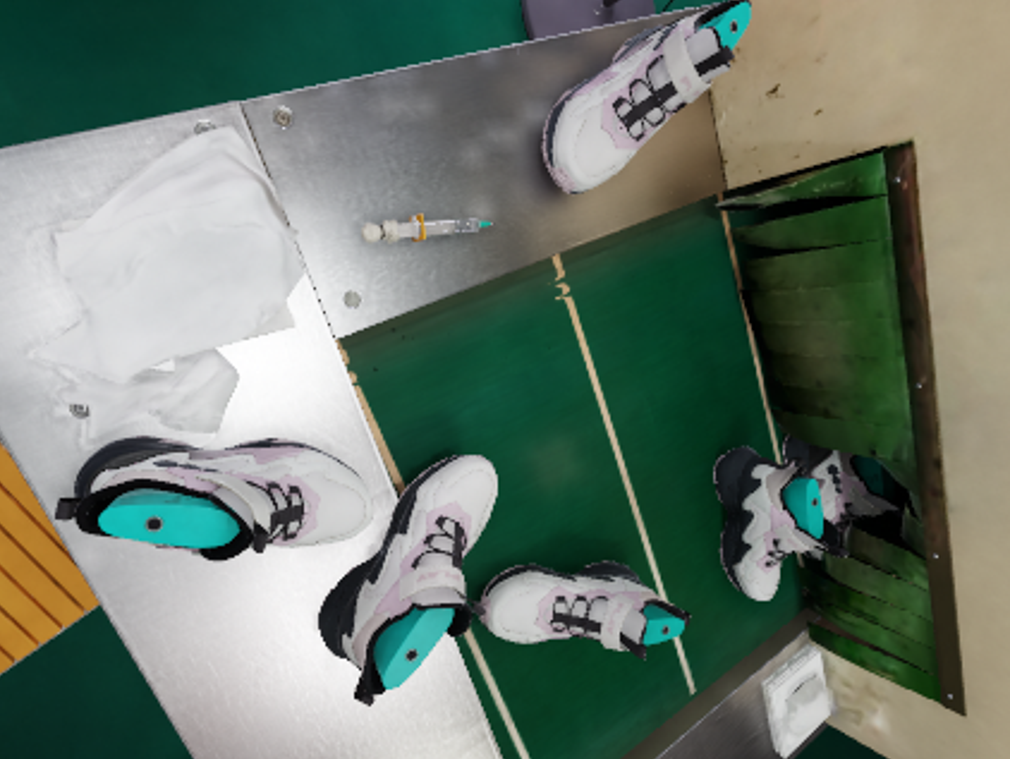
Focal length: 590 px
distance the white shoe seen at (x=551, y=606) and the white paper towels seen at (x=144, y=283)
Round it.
I'd say 23 inches.

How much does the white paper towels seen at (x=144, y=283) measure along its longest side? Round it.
My estimate is 10 inches.

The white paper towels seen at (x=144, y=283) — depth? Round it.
Estimated at 20 inches.

